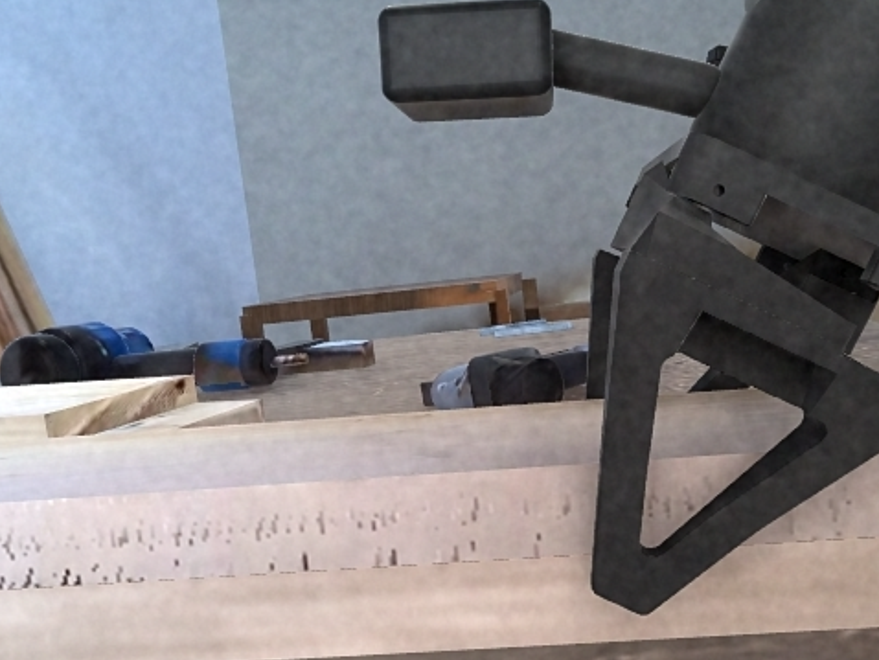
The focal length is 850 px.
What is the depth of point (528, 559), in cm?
19.7
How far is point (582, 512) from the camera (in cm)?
19.5
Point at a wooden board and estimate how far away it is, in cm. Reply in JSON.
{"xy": [186, 625], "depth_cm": 20.2}
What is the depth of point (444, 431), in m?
0.24
